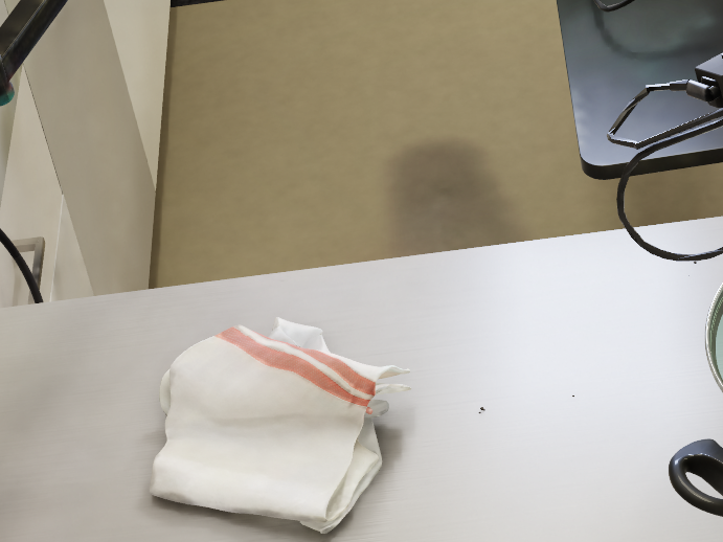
From where the camera sits, does the white cloth at column 264, row 418 lie nearer than point column 467, row 117?
Answer: Yes
Guess how far point column 663, row 444 is from the lens. [feet] A rough figure will do.
Answer: That's 6 feet.
How far back from the lens is point column 115, row 487, in feet? A rough figure will do.
Answer: That's 6 feet.
How far is the drawer at column 37, row 221 from point column 663, row 444, in feet? A rough figure will do.
Answer: Roughly 3 feet.
Give the depth of the drawer at column 37, row 221 relative to the camera. [feet] A rough figure will do.
Answer: That's 9 feet.
Please identify which of point column 159, row 264 and point column 587, row 71 is nearest the camera.
Answer: Point column 587, row 71 is closer to the camera.
in the picture how much farther away point column 45, row 217 is than point column 626, row 224
[feet] A rough figure will do.
Answer: 4 feet, approximately.
